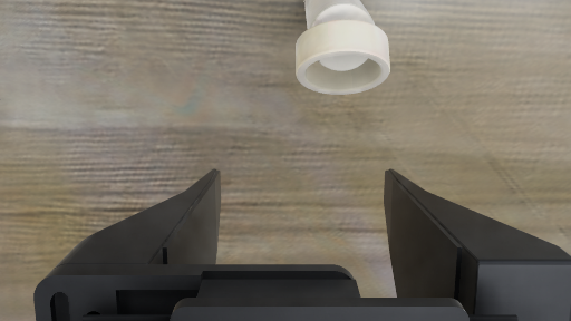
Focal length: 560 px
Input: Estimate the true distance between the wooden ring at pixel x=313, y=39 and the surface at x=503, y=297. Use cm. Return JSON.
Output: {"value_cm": 14.0}
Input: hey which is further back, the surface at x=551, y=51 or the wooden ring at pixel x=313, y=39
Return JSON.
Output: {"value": "surface at x=551, y=51"}
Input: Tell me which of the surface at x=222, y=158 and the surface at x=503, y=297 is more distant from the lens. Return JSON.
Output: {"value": "surface at x=222, y=158"}
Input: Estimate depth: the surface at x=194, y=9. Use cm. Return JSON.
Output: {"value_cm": 32.0}
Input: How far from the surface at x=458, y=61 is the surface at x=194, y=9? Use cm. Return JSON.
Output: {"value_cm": 15.8}
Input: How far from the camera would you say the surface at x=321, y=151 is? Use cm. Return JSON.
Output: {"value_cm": 35.7}
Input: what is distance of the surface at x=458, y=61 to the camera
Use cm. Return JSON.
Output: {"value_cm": 33.3}
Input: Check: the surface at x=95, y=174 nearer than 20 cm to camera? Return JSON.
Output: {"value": false}
